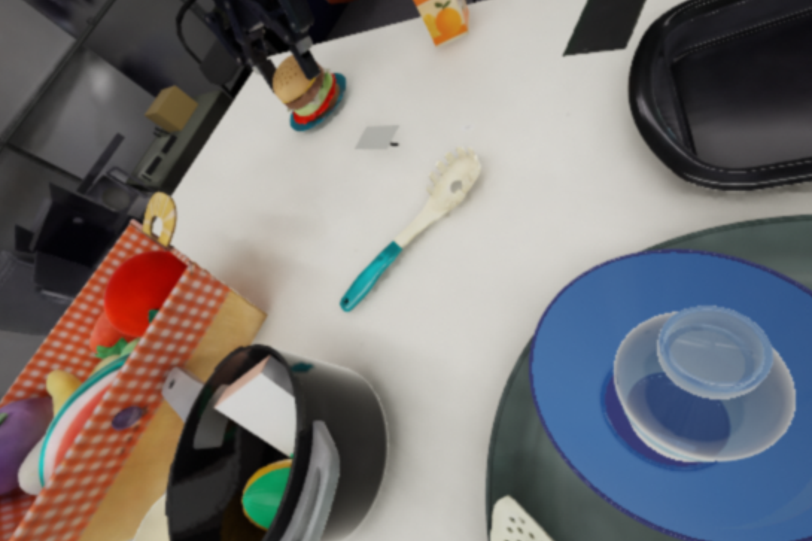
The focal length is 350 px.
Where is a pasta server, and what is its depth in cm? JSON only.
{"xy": [441, 203], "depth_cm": 29.4}
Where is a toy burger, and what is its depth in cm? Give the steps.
Location: (291, 87)
Opposite edges: (283, 103), (329, 68)
Apparent size = √((329 − 283)² + (103 − 68)²) = 58 px
Actual size ≈ 7.4 cm
Distance = focal length × actual size / apparent size = 350 × 7.4 / 58 = 44.7 cm
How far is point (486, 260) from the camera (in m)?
0.26
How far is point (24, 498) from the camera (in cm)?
30.0
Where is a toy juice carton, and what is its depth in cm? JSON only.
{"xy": [438, 8], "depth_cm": 35.8}
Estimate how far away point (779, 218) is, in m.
0.15
